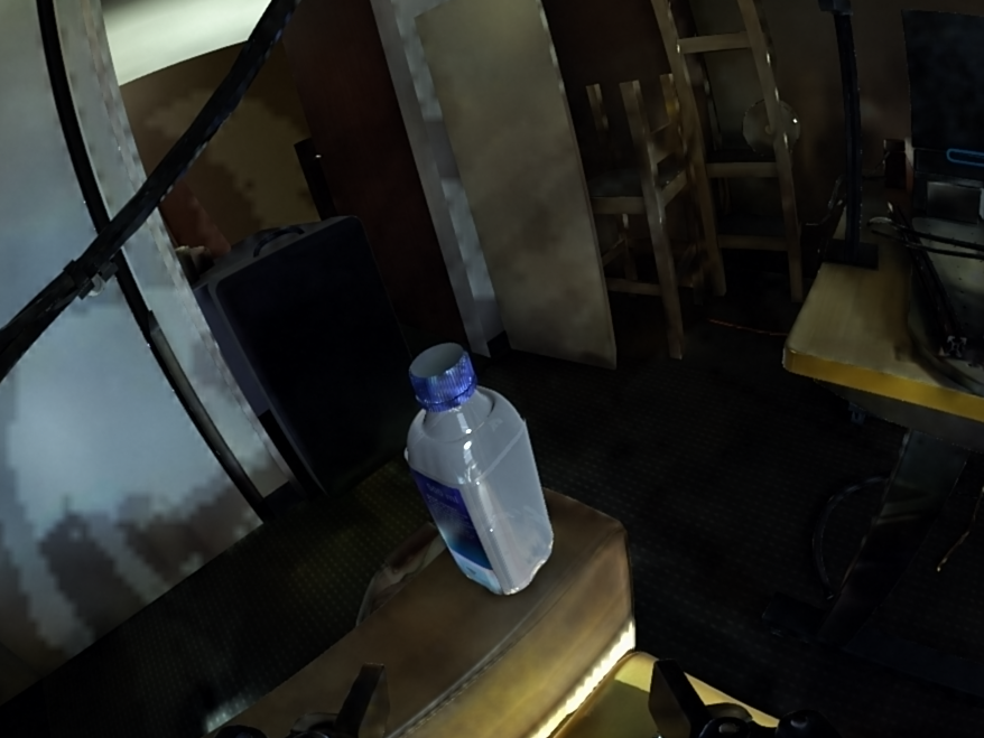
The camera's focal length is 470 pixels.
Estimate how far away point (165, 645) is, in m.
0.991
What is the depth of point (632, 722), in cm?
36.2
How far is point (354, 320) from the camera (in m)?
1.265
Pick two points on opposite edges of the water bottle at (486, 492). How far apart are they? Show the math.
Physical size ~ 7.1 cm
Edge pixels: (432, 516), (537, 471)
Size in the image = sqrt((537 - 432)**2 + (516 - 471)**2) = 114 px
